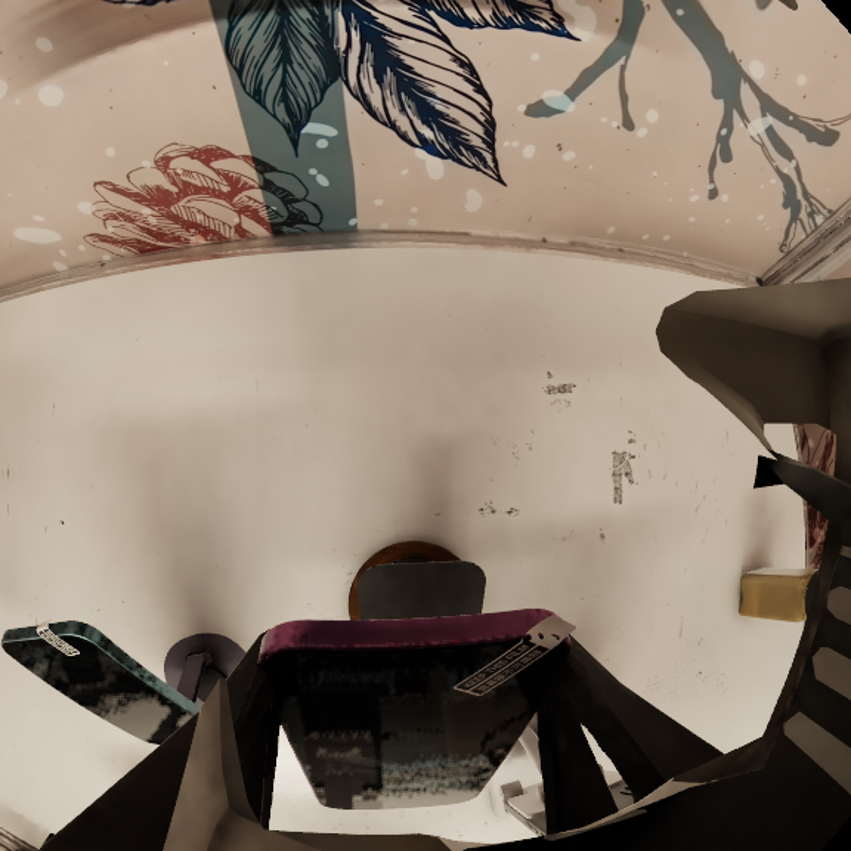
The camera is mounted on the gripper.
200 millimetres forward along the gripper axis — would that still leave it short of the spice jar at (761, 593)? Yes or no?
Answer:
no
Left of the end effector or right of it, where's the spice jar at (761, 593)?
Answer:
It's right for the spice jar at (761, 593).
